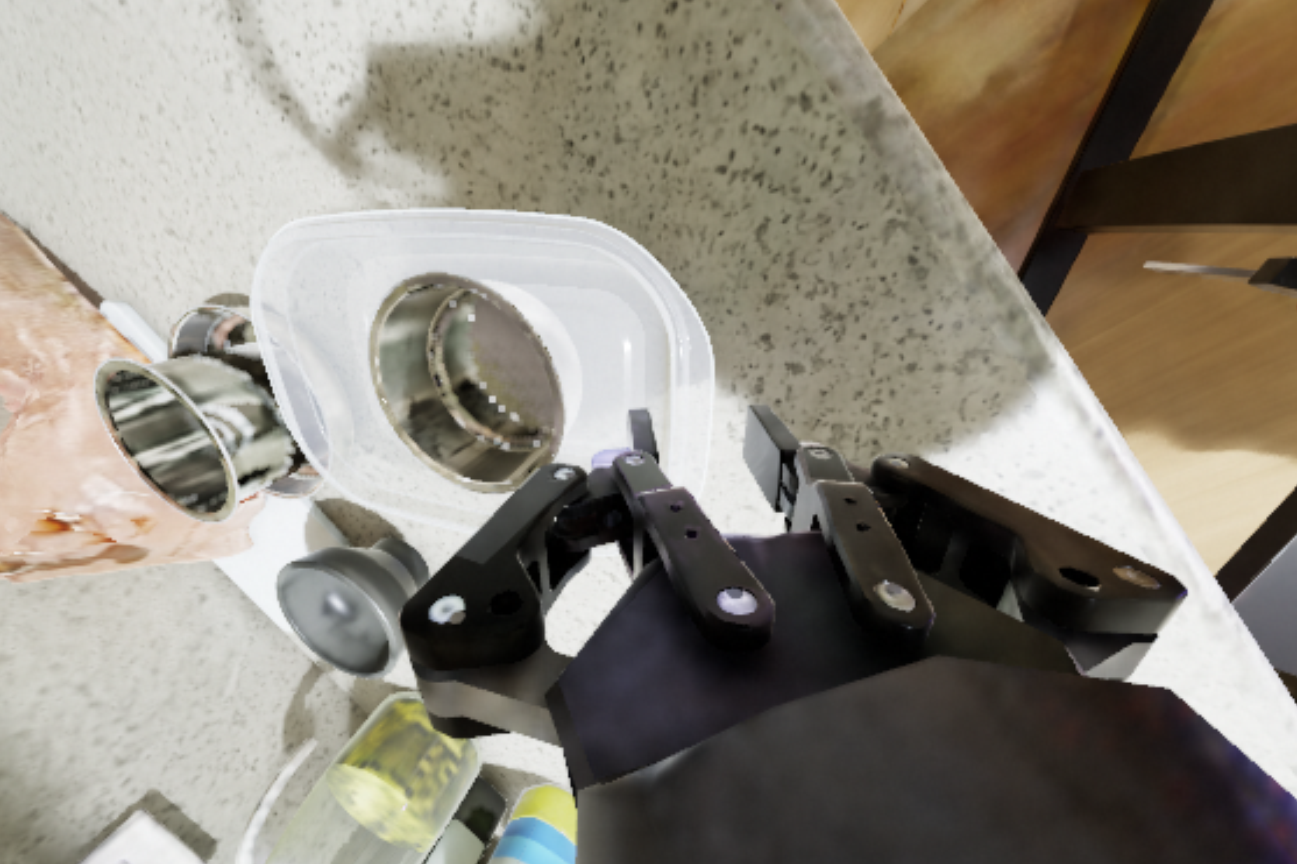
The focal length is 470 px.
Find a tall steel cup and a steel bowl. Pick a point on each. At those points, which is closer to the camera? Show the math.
Tall steel cup: at (210, 457), depth ~ 32.2 cm
Steel bowl: at (504, 390), depth ~ 27.1 cm
Depths: 27.1 < 32.2
Closer to the camera: steel bowl
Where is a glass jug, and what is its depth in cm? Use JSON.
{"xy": [401, 804], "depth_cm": 36.9}
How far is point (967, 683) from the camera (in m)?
0.040
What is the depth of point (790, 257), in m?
0.201
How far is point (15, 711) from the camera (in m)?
0.343
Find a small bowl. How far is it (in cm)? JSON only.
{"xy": [324, 611], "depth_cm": 35.0}
